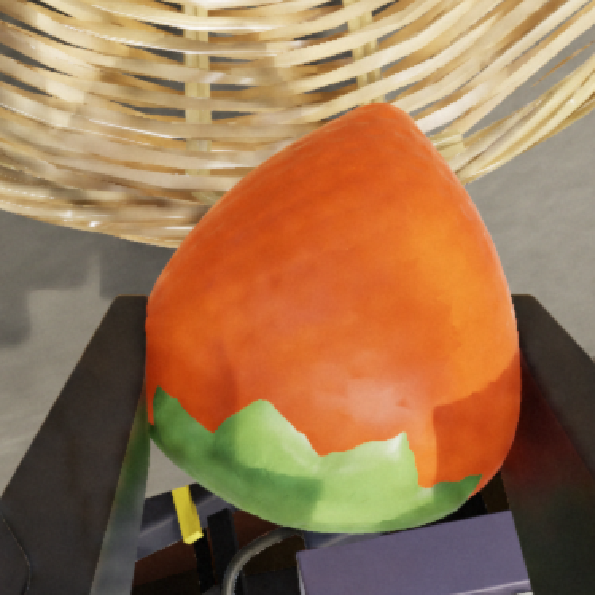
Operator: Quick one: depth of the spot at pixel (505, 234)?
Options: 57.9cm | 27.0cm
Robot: 27.0cm
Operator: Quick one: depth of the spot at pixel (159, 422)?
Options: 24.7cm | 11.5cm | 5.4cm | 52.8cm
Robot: 11.5cm
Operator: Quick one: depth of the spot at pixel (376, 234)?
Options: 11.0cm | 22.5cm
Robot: 11.0cm
